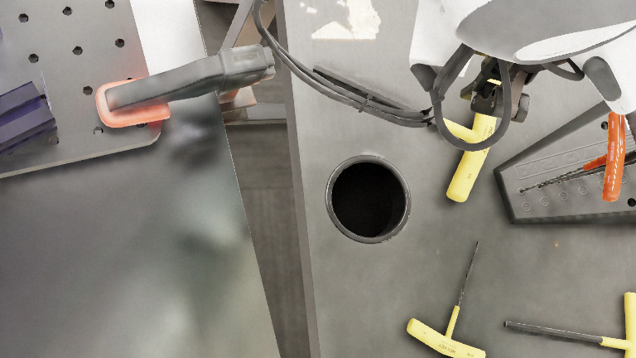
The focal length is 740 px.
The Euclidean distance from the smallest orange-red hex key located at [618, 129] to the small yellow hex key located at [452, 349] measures 24.0 cm.
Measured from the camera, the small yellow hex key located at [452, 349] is 67.2 cm away.
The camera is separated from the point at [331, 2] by 71.8 cm.
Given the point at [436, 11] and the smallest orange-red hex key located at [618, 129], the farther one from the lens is the smallest orange-red hex key located at [618, 129].
